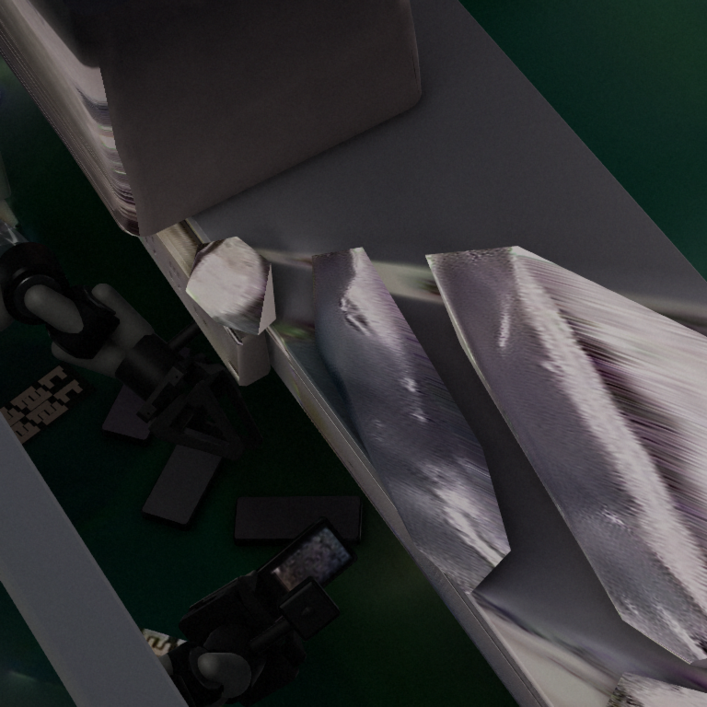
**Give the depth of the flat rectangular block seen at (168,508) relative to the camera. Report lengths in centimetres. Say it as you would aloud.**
two hundred seventy-three centimetres

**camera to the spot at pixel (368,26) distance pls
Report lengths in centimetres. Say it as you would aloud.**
two hundred twenty-four centimetres

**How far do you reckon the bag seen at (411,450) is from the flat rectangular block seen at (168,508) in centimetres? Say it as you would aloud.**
sixty-eight centimetres

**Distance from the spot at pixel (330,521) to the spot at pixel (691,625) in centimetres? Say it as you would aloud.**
eighty centimetres

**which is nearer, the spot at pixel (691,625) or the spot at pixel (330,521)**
the spot at pixel (691,625)

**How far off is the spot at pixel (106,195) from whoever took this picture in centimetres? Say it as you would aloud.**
two hundred twenty-eight centimetres

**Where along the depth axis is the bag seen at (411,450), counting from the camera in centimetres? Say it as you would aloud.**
two hundred nine centimetres

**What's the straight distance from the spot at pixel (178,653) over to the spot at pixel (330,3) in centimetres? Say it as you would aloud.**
fifty-eight centimetres

